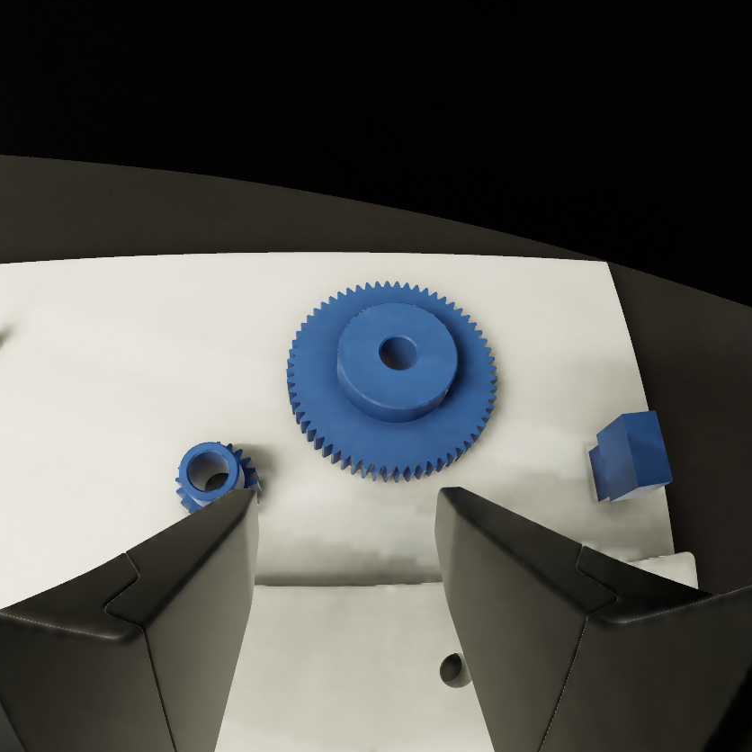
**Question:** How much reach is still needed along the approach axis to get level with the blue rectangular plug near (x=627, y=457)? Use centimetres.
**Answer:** 3.1 centimetres.

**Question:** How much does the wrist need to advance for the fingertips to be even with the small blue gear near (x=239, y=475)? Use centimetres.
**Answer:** 3.5 centimetres.

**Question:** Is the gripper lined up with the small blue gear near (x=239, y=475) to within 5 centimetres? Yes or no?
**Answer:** Yes.

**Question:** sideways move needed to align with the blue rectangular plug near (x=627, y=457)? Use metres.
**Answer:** Right: 0.077 metres.

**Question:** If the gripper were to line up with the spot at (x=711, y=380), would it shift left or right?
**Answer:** Right.

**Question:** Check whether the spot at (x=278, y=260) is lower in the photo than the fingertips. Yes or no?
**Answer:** No.

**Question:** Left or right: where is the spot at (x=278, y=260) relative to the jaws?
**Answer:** Left.

